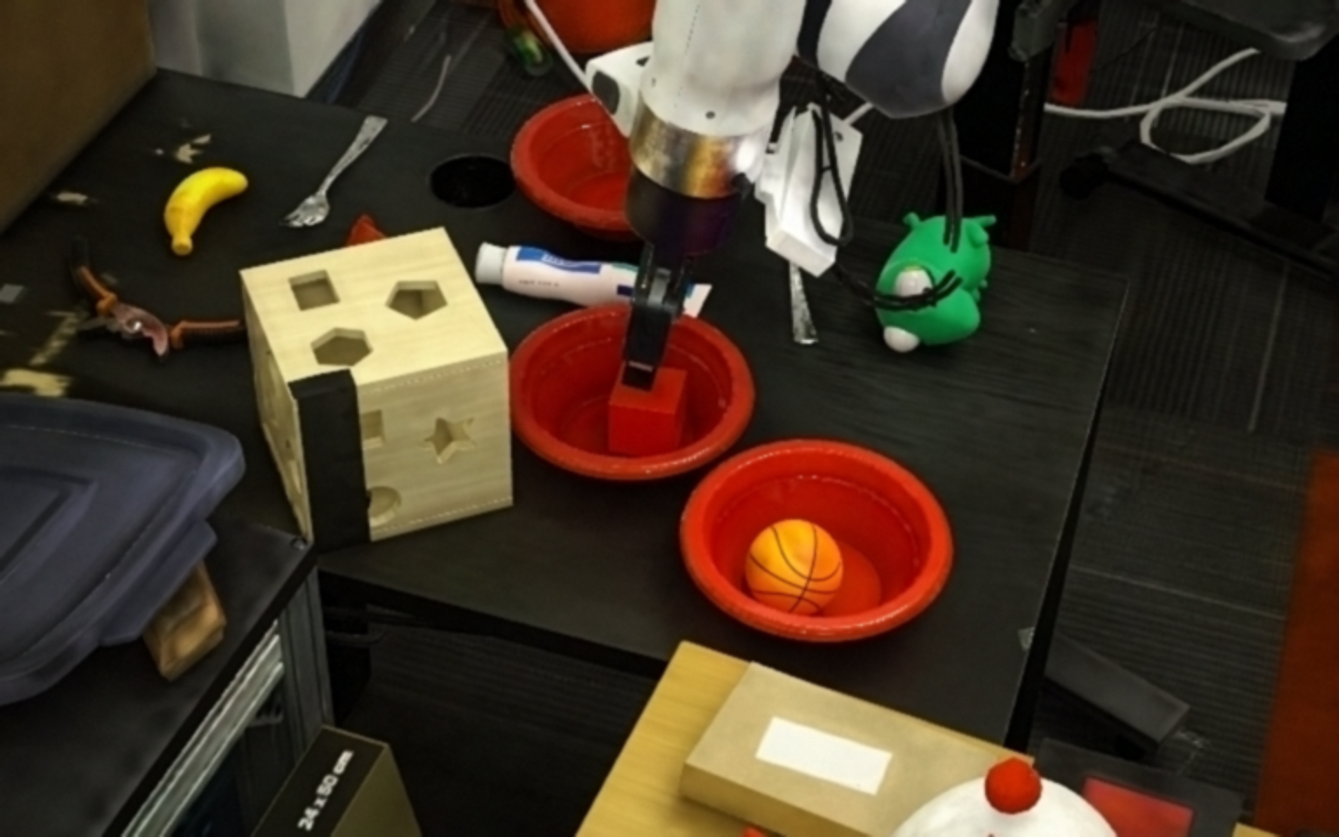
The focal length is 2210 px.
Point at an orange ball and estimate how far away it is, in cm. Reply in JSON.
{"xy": [813, 562], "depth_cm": 140.5}
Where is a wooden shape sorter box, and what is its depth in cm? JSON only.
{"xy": [368, 328], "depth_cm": 143.2}
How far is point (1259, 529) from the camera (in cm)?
255.1
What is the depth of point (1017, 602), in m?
1.46
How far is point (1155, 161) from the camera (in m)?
2.99
